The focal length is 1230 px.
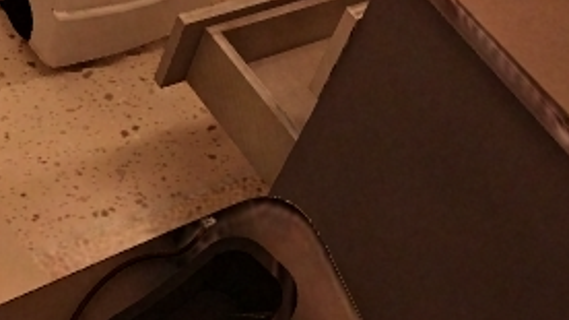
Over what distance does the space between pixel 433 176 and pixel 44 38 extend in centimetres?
97.1

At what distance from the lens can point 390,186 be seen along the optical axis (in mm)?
1451

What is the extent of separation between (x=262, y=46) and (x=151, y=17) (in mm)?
471

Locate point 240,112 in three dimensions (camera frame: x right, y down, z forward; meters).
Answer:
(-0.061, -0.066, 1.698)

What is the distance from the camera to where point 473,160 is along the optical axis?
1334mm

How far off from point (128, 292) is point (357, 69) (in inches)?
20.23

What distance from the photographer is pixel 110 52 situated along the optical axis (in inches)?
87.84

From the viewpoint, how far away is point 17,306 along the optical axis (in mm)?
978

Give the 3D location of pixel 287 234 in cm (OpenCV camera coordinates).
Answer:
(0.3, 6.7, 111.5)

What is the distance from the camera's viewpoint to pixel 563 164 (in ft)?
4.053

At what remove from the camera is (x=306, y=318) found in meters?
1.062

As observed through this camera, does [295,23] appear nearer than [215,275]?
No

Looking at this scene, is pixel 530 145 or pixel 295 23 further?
pixel 295 23

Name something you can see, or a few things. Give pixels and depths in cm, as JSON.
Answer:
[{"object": "drawer", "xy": [347, 27], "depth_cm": 142.0}]

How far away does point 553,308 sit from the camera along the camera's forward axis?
4.289ft

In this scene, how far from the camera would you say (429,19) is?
1319 mm

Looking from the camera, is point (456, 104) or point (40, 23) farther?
point (40, 23)

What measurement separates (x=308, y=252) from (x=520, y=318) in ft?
1.154
